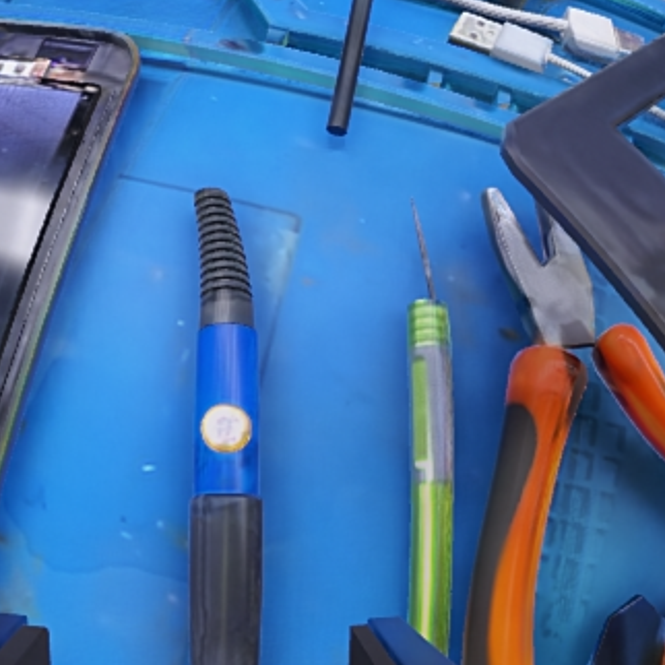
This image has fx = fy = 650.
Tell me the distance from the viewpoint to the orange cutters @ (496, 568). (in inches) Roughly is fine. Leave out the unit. 5
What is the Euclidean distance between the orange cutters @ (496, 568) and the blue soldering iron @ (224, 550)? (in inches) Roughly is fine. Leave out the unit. 2
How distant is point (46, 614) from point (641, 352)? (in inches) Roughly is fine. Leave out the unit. 5
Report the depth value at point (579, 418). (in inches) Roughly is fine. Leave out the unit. 6
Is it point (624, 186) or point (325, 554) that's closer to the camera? point (624, 186)
